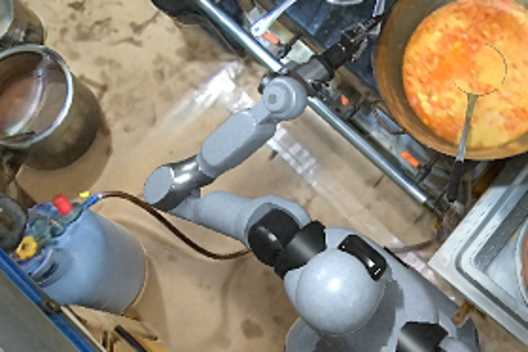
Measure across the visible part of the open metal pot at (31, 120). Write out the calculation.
True span ≈ 46.5 cm
Edge pixels: (2, 51), (65, 168)
Span in pixels = √((65 − 2)² + (168 − 51)²) = 133 px
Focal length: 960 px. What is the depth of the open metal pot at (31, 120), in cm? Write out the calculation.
Distance from the camera = focal length × true span / span in pixels = 960 × 46.5 / 133 = 335.6 cm
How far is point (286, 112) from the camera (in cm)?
203.5
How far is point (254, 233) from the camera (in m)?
1.907
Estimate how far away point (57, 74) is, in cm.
331.9
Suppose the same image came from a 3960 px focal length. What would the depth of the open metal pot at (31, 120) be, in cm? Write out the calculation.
Distance from the camera = focal length × true span / span in pixels = 3960 × 46.5 / 133 = 1384.5 cm
